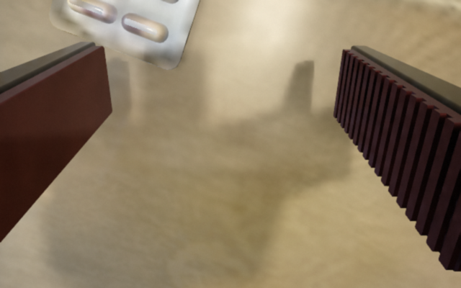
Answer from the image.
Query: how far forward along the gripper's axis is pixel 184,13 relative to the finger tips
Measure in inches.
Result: 1.7
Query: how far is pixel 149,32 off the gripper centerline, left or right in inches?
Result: 1.2 left
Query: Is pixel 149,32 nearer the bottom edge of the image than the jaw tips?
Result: no
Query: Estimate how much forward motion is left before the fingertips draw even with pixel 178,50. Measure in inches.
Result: 1.6
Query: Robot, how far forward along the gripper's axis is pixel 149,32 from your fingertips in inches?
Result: 1.3
